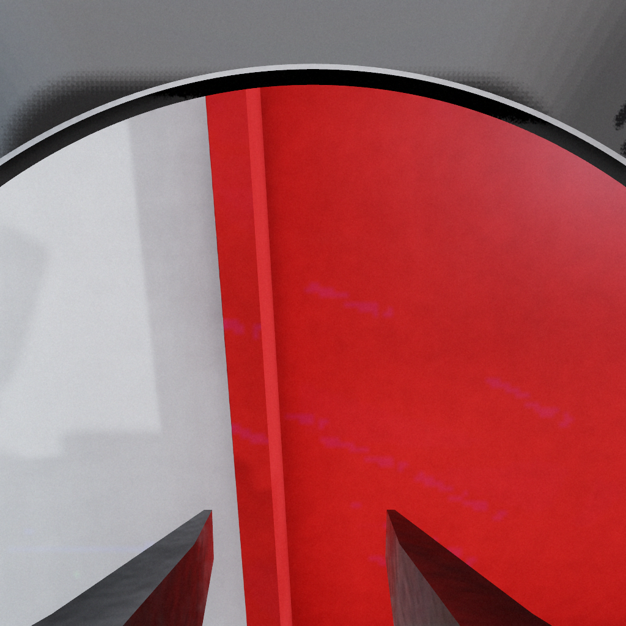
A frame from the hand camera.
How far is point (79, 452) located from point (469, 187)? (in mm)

around 134 mm

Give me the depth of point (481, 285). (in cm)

around 15.0 cm

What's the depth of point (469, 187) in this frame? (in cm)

around 14.5 cm

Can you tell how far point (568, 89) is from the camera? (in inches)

around 0.6 in

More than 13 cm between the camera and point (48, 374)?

yes

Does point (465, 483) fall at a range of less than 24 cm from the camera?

yes

